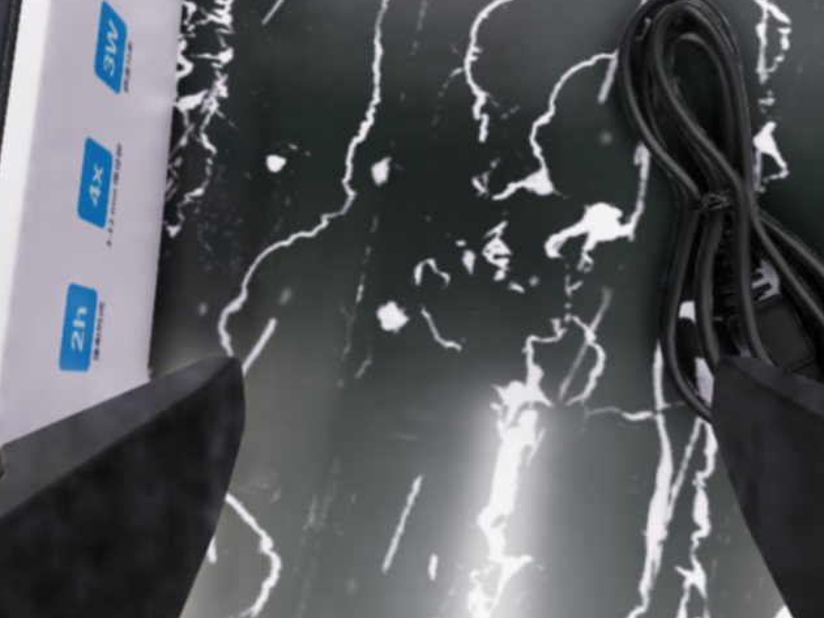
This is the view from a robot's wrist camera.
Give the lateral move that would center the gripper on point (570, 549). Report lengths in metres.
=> 0.024 metres to the right
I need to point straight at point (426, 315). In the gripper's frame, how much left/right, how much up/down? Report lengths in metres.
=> 0.009 metres to the left, 0.021 metres down
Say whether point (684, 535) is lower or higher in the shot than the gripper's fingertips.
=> lower
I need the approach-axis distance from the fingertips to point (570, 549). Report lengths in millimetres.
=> 56 millimetres
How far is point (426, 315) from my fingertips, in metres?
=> 0.084 metres
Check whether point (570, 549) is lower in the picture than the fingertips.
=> yes
